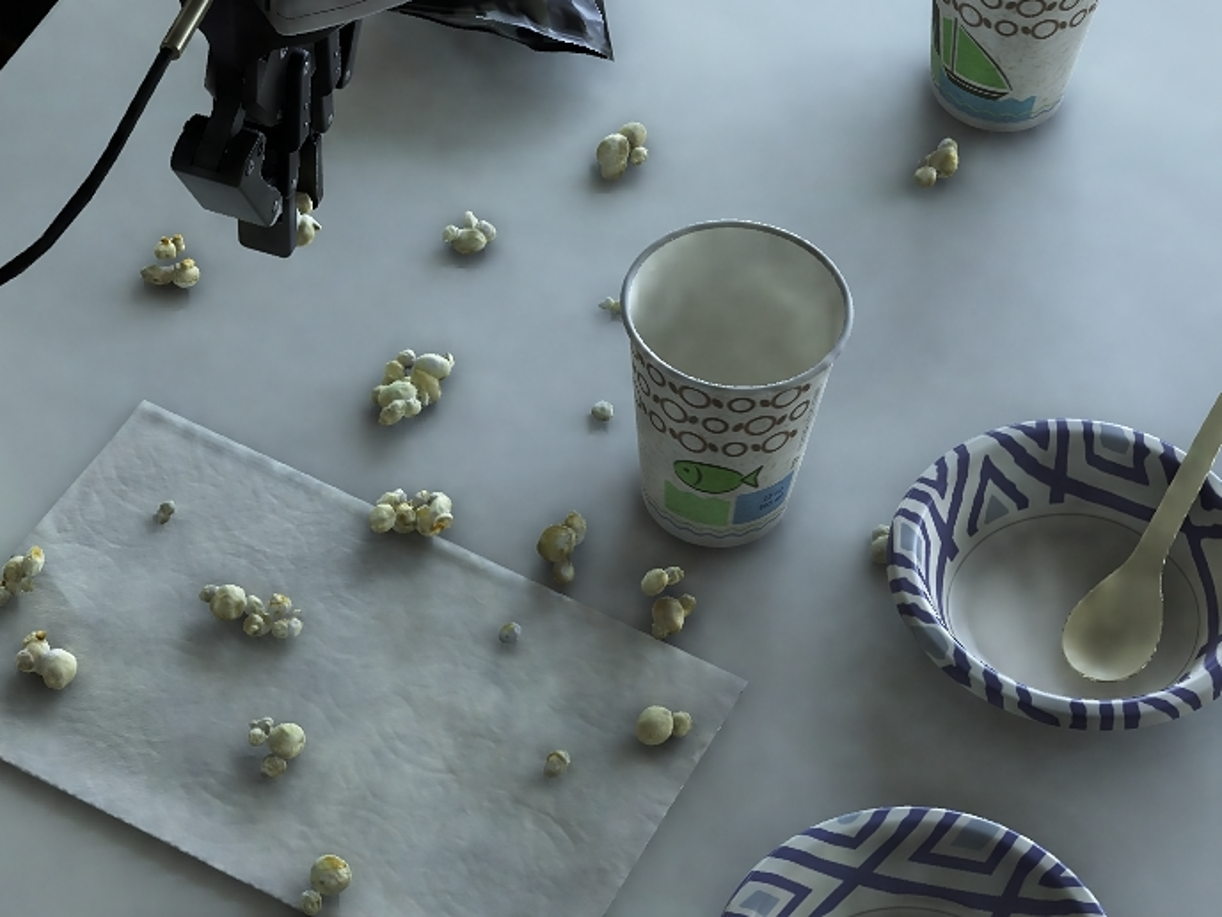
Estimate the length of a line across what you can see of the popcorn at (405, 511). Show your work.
Physical size ≈ 3.1 cm
Edge pixels: (373, 509), (450, 515)
Size in the image = √((450 - 373)² + (515 - 509)²) = 77 px
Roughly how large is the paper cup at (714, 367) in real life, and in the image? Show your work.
Physical size ≈ 13.0 cm
Edge pixels: (657, 522), (767, 225)
Size in the image = √((767 - 657)² + (522 - 225)²) = 317 px
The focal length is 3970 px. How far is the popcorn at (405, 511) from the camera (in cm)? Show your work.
Distance = focal length · physical size / size in the image = 3970 · 3.1 / 77 = 159.8 cm
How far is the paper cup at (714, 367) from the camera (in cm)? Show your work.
Distance = focal length · physical size / size in the image = 3970 · 13.0 / 317 = 162.8 cm
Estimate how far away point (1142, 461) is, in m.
1.585
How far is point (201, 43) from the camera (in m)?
1.760
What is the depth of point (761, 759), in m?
1.523
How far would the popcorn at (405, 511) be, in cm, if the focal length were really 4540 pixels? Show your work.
Distance = focal length · physical size / size in the image = 4540 · 3.1 / 77 = 182.8 cm
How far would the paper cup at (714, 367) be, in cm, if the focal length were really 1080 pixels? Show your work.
Distance = focal length · physical size / size in the image = 1080 · 13.0 / 317 = 44.3 cm
